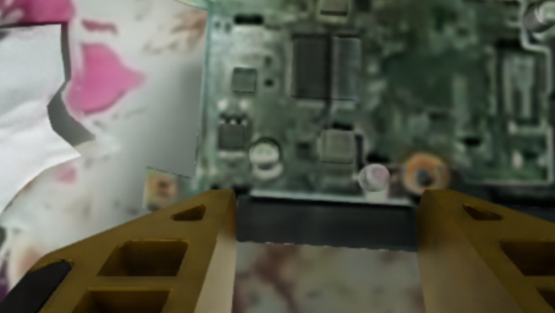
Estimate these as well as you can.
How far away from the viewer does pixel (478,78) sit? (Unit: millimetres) 111 mm
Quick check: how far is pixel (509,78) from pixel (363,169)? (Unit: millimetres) 39 mm
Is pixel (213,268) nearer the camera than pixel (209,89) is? yep
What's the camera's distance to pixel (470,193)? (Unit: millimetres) 108 mm
